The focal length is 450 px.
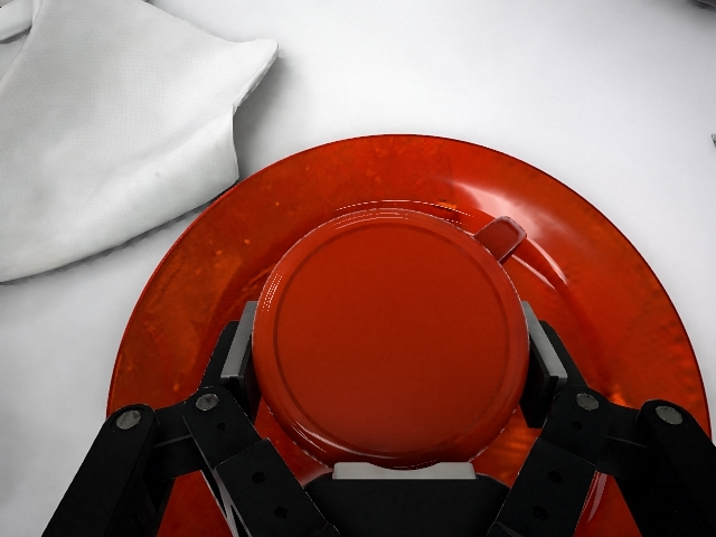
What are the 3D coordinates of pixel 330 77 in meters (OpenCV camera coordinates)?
(-0.018, -0.124, 0.290)

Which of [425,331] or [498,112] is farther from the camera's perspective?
[498,112]

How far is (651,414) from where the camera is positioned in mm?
106

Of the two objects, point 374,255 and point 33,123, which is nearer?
point 374,255

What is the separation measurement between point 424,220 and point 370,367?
0.047m

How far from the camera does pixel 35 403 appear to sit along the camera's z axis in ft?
0.743

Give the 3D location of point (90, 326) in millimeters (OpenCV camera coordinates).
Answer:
(-143, 31, 239)

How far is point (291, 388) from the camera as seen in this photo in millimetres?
121

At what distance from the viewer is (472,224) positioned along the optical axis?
0.235m

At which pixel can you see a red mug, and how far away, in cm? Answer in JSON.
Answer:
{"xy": [387, 317], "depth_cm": 12.8}

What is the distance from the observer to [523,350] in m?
0.124

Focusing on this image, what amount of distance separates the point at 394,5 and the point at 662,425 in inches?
11.96

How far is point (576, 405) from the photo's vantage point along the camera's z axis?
0.111m

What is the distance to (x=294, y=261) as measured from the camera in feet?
0.434

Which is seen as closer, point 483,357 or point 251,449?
point 251,449

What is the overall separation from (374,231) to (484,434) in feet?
0.213

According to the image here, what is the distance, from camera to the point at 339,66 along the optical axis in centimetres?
29.3

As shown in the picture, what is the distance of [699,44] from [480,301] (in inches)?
11.74
